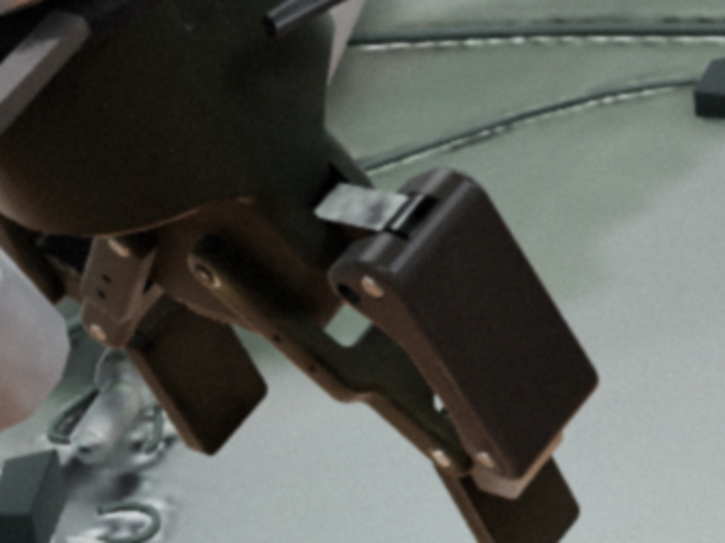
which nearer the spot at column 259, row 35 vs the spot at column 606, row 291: The spot at column 259, row 35
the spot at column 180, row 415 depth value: 31.1 in
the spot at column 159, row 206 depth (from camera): 26.4 in
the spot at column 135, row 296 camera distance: 29.2 in
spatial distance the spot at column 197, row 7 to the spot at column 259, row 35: 0.7 in
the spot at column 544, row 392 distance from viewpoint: 27.1 in
